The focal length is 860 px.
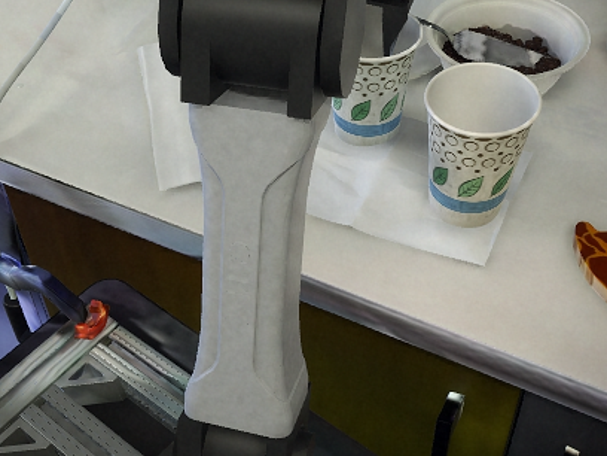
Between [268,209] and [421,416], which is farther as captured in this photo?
[421,416]

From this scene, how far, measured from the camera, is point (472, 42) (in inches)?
34.22

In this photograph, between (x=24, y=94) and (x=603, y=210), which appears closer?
(x=603, y=210)

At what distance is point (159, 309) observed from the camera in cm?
80.5

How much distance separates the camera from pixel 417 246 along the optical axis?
724 mm

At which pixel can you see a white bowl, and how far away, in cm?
(514, 5), 89.4 cm

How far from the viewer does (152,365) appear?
0.713 meters

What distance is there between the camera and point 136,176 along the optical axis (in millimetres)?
794

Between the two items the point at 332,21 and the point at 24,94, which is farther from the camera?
the point at 24,94

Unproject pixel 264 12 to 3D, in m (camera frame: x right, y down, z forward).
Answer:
(-0.018, -0.099, 0.393)

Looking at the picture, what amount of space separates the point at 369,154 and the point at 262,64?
39.7 centimetres

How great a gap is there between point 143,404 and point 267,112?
0.380 meters

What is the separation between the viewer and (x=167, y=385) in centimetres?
71.3

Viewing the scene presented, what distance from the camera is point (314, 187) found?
777 millimetres

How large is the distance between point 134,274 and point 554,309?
0.409 m

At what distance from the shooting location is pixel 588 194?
76.7 cm

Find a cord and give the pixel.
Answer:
(9,81)

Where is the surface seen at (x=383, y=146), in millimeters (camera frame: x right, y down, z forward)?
(73, -75, 798)

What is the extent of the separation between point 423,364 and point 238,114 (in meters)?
0.380

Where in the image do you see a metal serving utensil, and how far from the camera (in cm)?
(508, 54), 86.7 cm
